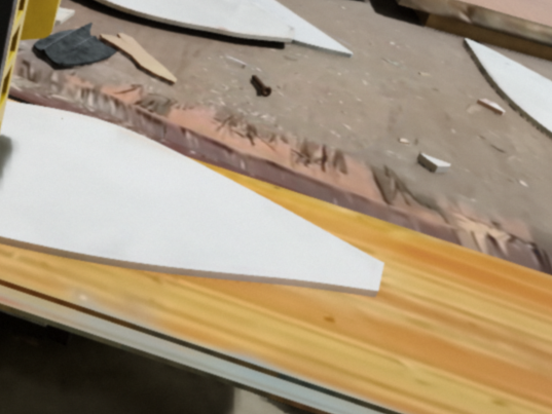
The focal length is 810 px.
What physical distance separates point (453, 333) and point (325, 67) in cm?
24.4

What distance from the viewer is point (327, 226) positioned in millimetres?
303

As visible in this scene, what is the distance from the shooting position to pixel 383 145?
0.41 m

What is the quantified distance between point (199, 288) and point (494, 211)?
0.634 ft

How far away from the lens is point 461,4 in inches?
23.83

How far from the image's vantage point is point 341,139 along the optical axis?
40.5 cm

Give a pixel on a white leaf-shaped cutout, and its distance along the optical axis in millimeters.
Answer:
(155, 202), 275 millimeters

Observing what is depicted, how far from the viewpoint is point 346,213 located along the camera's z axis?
316 millimetres

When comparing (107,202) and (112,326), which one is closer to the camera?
(112,326)

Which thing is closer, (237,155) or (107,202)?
(107,202)

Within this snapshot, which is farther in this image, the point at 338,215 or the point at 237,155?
the point at 237,155

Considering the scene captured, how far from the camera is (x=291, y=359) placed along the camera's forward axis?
235 mm

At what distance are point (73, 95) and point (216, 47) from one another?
0.11m

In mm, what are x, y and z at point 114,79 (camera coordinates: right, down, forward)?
(-76, -61, 378)

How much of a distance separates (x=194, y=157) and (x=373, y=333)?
13.2 centimetres

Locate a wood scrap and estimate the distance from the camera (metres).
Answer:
(129, 41), 0.414 metres

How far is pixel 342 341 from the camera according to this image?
0.25m

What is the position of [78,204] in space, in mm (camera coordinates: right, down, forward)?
(-65, -1, 260)

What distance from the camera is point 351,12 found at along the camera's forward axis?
58.8cm
